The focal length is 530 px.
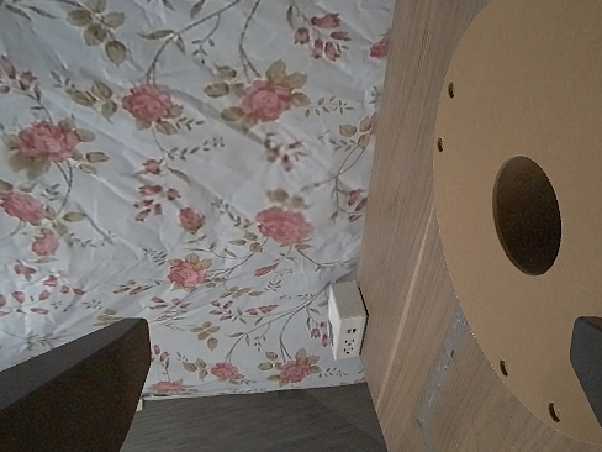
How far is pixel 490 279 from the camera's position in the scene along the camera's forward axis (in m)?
0.280

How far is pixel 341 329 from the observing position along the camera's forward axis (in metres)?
0.844

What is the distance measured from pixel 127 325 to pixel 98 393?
0.054ft

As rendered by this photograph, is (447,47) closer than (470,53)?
No

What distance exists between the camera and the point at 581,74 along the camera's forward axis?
7.37 inches

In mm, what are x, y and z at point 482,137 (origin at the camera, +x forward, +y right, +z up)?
(264, 92, 45)

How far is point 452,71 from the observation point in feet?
0.939

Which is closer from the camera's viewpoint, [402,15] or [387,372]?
[402,15]

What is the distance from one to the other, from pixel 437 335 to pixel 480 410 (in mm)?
96

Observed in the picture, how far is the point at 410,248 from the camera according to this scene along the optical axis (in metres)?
0.596

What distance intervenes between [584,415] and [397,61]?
0.412m

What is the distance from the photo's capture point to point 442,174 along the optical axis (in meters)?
0.320

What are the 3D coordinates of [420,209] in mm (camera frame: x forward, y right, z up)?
(547, 124, 17)

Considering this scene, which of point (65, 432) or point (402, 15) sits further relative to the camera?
point (402, 15)

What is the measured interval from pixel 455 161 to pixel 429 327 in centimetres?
31.4

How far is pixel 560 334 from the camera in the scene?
8.83 inches

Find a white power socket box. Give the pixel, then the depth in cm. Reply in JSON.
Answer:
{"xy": [349, 345], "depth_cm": 89.1}

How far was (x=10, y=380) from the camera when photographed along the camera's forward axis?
0.252 ft
